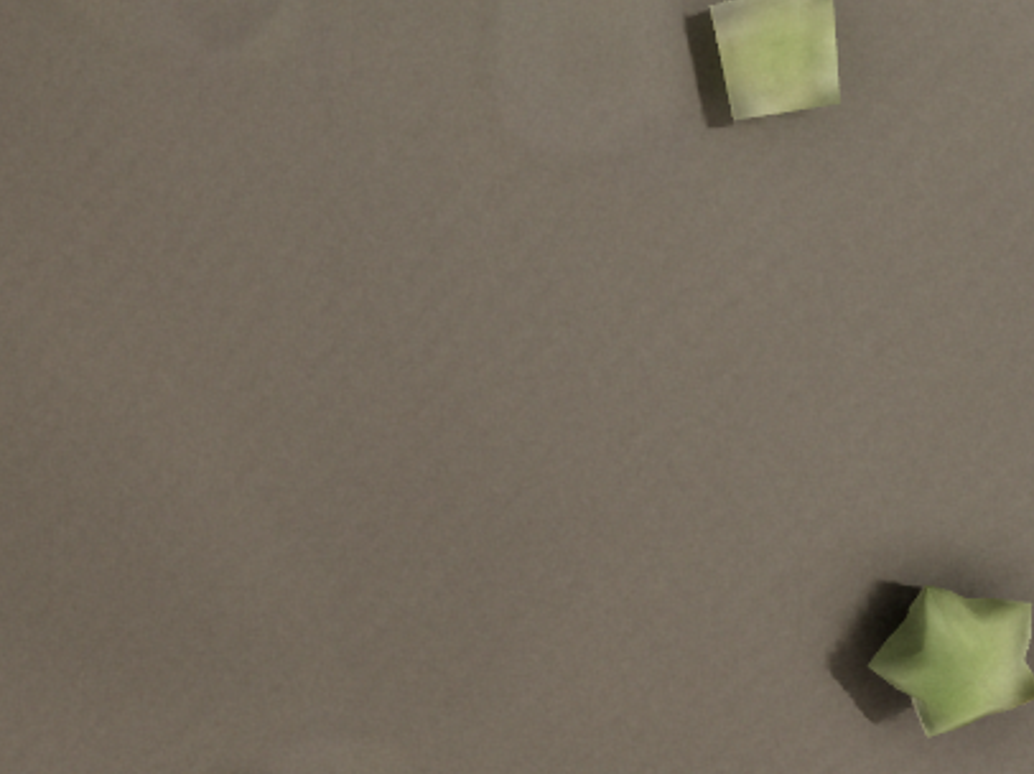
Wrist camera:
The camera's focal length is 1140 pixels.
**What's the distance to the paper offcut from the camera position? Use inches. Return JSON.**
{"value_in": 3.7}

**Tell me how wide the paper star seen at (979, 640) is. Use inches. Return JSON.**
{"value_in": 0.6}

